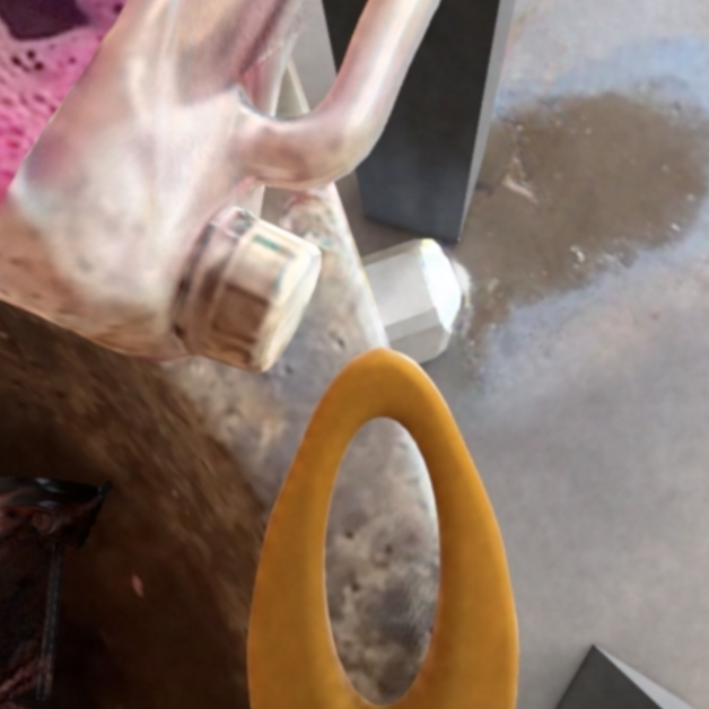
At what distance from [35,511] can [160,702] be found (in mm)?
161

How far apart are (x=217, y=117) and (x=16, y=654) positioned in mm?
344

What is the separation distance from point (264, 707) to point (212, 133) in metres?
0.168

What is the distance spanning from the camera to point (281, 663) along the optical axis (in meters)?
0.121

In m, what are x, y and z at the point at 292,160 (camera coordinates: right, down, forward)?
(-0.018, -0.057, 0.252)

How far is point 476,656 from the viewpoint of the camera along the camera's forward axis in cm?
12.1

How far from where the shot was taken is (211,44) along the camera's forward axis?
0.783 ft

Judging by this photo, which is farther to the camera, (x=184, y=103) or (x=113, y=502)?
(x=113, y=502)

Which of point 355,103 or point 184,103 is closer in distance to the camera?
point 184,103

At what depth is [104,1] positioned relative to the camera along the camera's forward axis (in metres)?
0.325

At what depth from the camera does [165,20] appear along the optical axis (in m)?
0.223

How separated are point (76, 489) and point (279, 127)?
0.313m

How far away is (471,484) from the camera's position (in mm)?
117

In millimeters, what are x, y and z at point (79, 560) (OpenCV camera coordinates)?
(-187, 140, 576)

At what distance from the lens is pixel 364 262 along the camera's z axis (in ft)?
3.135

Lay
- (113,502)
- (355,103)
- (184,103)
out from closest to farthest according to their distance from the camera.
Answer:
(184,103)
(355,103)
(113,502)

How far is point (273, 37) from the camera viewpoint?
0.288 meters

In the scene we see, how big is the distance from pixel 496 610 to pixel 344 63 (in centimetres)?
18.9

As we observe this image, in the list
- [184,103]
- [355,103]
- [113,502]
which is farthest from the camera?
[113,502]

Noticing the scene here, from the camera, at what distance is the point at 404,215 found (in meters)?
1.169

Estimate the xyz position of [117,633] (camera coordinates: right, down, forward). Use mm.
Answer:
(-161, 190, 575)

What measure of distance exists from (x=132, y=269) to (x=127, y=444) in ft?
0.834
